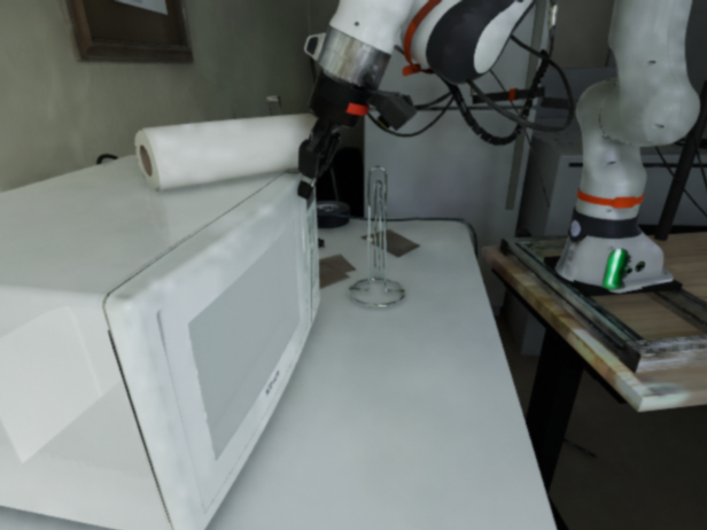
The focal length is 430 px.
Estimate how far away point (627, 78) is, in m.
0.715
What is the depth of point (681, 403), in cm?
66.9
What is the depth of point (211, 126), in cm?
60.6
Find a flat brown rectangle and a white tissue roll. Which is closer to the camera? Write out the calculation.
Flat brown rectangle: at (404, 244), depth ≈ 121.5 cm
White tissue roll: at (172, 143), depth ≈ 56.7 cm
Compare the depths: 56.7 < 121.5
Answer: white tissue roll
